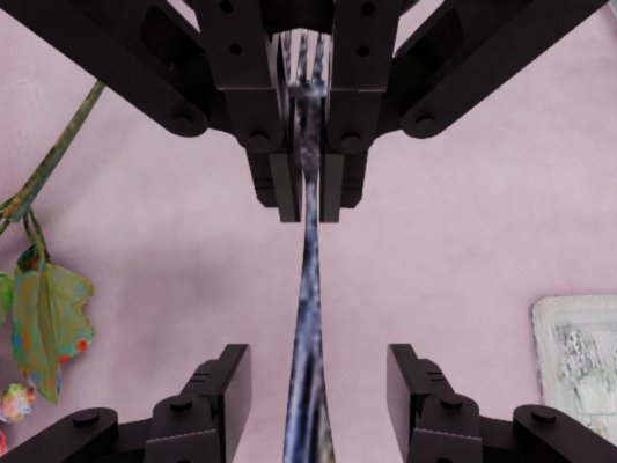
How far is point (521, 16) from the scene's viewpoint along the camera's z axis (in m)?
0.091

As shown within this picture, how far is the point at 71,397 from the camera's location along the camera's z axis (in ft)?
0.844

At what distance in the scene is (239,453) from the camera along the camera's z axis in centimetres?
24.7

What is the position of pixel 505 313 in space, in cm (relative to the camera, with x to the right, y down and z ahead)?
(11.0, 4.6, 26.0)

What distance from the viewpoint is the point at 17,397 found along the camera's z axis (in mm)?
229

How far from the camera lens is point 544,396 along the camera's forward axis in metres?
0.246

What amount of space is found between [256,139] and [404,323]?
0.172 metres

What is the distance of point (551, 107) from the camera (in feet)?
0.952

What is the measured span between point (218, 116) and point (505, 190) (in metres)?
0.210

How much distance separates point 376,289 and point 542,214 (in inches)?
4.28

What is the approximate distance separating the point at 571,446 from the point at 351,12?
9.1 centimetres

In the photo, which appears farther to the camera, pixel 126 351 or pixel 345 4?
pixel 126 351

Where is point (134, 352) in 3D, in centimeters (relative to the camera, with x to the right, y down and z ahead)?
(-9.4, 6.6, 26.2)

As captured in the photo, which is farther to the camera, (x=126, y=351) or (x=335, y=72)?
(x=126, y=351)

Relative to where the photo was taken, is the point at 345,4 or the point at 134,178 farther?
the point at 134,178

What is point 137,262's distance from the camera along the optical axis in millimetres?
274

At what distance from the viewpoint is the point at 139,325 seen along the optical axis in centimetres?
26.5
